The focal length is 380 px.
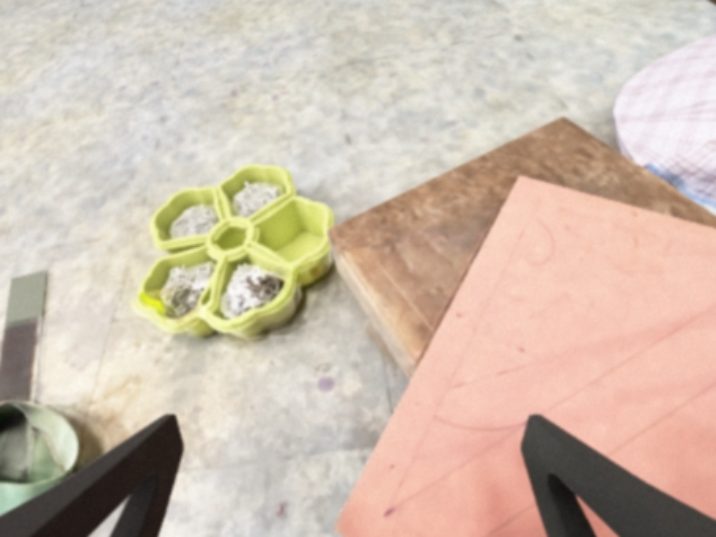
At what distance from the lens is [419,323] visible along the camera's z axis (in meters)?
0.264

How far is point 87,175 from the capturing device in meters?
0.611

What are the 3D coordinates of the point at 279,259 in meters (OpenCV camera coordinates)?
(-0.084, -0.009, 0.402)

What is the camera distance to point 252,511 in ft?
1.067

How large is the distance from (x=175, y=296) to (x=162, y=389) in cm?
9.9

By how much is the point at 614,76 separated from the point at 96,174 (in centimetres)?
81.0

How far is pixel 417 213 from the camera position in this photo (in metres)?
0.317

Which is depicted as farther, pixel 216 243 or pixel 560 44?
pixel 560 44

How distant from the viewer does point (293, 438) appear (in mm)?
355

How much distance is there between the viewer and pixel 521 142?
1.131ft

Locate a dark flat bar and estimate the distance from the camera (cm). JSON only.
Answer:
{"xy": [14, 378], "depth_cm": 41.8}

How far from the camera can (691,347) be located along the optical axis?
0.220 metres

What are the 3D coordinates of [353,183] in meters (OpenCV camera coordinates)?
(-0.008, -0.115, 0.530)

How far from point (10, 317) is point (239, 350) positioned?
12.43 inches

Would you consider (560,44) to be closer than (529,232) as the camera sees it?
No

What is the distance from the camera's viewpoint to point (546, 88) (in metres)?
0.589

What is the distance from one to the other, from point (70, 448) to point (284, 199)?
0.329 meters

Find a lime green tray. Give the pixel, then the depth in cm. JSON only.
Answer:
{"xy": [290, 225], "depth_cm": 46.6}

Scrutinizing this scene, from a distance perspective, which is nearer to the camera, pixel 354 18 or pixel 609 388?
pixel 609 388
